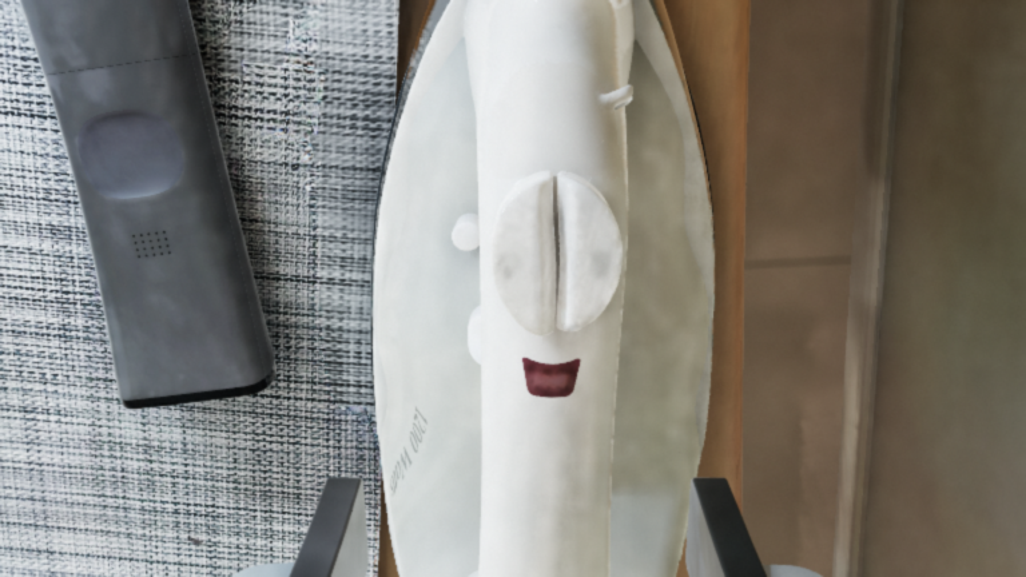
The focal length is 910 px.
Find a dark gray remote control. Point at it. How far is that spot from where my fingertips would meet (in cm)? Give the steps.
Where the fingertips would meet: at (525, 503), depth ≈ 19.5 cm
Dark gray remote control: at (146, 166), depth ≈ 28.3 cm
Ahead = object depth - fingertip depth = 28.3 - 19.5 = 8.8 cm
Right of the fingertips ≈ -11.7 cm
Down from the fingertips ≈ -8.4 cm
Distance = sqrt(ahead^2 + right^2 + down^2) = sqrt(8.8^2 + (-11.7)^2 + (-8.4)^2) = 16.9 cm
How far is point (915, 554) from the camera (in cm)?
85.5
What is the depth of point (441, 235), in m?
0.28
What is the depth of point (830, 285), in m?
0.96
